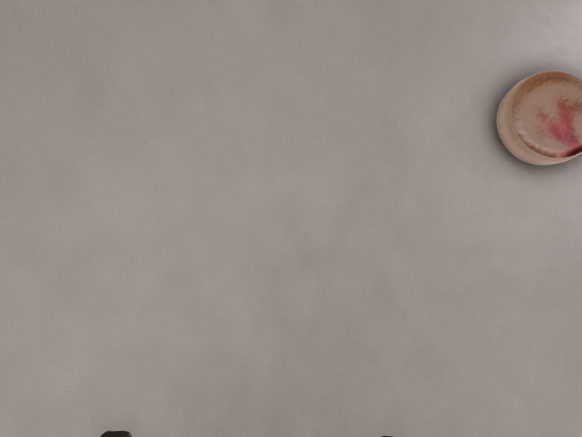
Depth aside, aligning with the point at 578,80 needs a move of 89 mm right and 53 mm up.
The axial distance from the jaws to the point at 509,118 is 76 mm.
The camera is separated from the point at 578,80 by 137 mm.
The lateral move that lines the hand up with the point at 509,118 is 70 mm right.
